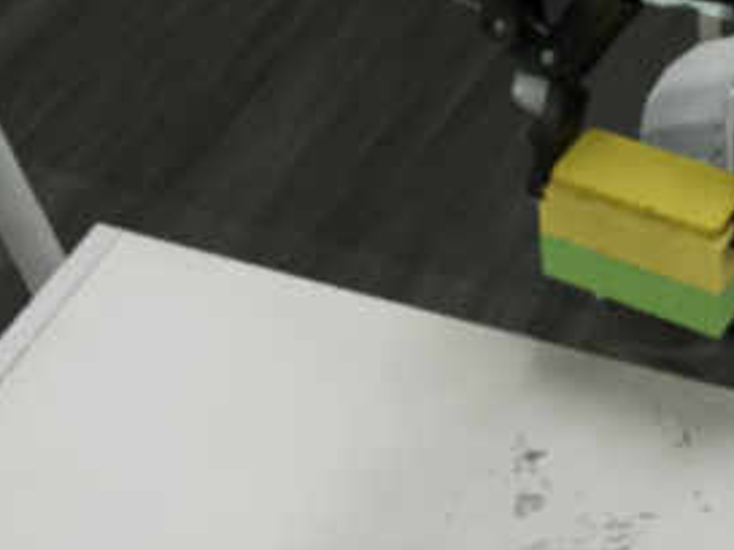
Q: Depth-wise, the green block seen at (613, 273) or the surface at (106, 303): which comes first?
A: the green block seen at (613, 273)
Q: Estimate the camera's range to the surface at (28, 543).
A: 54.7 centimetres
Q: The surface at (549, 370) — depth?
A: 56.2 centimetres
